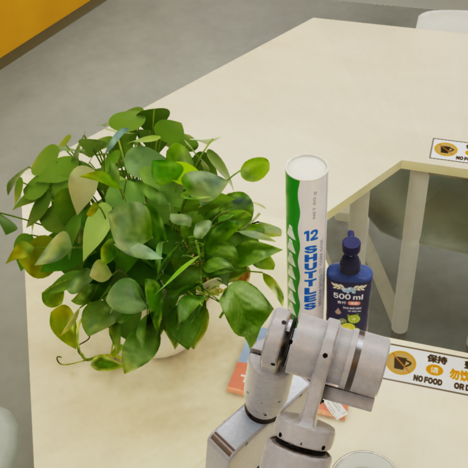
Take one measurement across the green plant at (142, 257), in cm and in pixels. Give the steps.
Actual size ≈ 44.1 cm
Edge pixels: (116, 113), (160, 357)
Apparent size = √((160 - 116)² + (357 - 113)²) = 248 px
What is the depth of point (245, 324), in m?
1.23
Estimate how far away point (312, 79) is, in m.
2.12
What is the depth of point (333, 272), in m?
1.38
